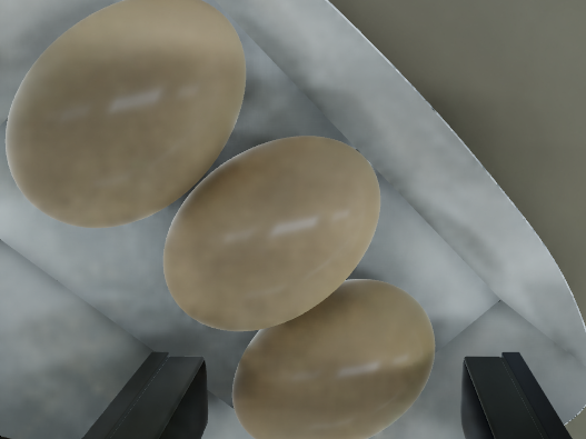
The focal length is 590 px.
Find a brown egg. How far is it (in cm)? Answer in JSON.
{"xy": [291, 389], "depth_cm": 14.5}
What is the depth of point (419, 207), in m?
0.172
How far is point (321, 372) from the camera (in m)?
0.144
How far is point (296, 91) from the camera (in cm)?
15.9
